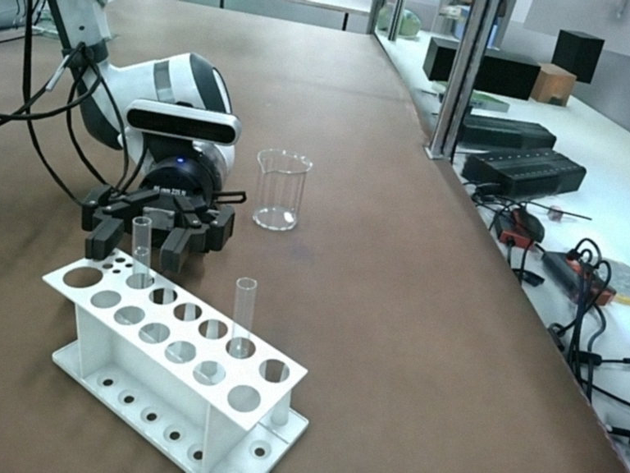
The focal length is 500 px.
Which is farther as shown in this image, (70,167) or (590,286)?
(70,167)

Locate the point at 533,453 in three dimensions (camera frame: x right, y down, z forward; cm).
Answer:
(20.3, 20.2, 46.8)

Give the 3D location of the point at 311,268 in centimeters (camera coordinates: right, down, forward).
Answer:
(-0.5, 4.3, 66.1)

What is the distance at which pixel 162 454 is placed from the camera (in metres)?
0.400

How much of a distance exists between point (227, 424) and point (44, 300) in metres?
0.272

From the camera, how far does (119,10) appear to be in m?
1.925

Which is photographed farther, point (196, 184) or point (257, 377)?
point (196, 184)

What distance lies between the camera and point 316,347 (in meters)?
0.536

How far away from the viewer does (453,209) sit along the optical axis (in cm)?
89.3

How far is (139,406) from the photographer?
428mm

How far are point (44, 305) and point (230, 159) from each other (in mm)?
289

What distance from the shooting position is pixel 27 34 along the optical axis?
50.6 centimetres

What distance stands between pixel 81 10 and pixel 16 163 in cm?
31.7

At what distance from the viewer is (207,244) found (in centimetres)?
47.3

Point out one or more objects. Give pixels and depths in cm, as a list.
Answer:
- clear test tube (143,272): 42.1 cm
- white rack (222,406): 33.4 cm
- glass beaker (272,188): 69.2 cm

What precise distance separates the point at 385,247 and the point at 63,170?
20.05 inches

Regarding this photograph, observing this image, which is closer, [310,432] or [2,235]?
[310,432]

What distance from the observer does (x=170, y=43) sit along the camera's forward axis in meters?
1.608
